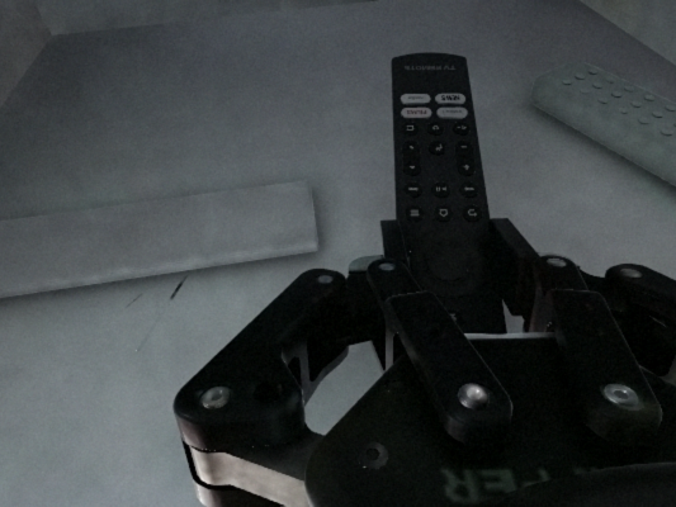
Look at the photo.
> what depth is the surface at (372, 301) at
A rough figure will do.
5in
> What distance separates the surface at (225, 439) from the light grey slab seen at (170, 226)? A rough figure will do.
7in
> Quick check: how far is the surface at (220, 265) from the surface at (232, 137)? A rough figure will do.
4in
> Let me check the distance from the surface at (341, 18) to the surface at (320, 454). A rough figure will do.
17in
> How far from the camera would you say the light grey slab seen at (170, 226) is? A rough figure will do.
9in
